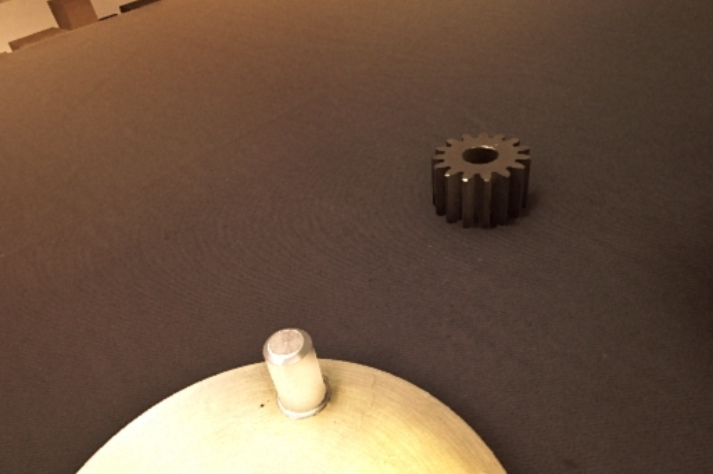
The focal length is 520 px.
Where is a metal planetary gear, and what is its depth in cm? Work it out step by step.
Position in the image: (500, 190)
Edge pixels: (431, 180), (528, 180)
Apparent span = 528 − 431 = 97 px
Actual span ≈ 4.2 cm
Depth = focal length × actual span ÷ apparent span = 520 × 4.2 ÷ 97 = 22.5 cm
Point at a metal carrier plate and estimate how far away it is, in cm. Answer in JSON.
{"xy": [362, 428], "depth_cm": 15.4}
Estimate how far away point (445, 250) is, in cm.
22.2
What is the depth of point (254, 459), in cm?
15.2
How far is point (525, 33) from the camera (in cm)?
39.9
